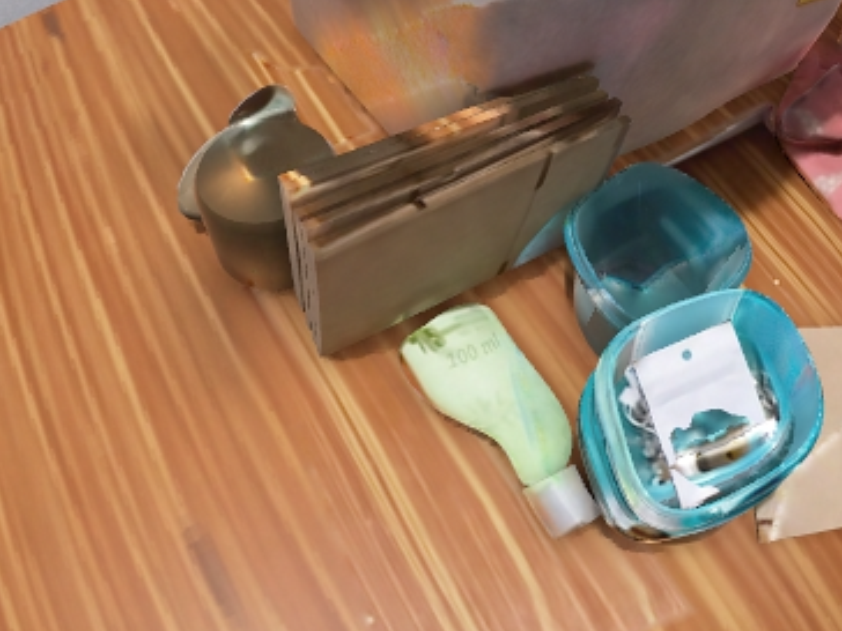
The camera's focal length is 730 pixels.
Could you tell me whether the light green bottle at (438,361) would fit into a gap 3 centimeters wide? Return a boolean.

false

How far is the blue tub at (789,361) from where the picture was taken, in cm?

34.0

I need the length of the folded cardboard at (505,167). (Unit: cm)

20.8

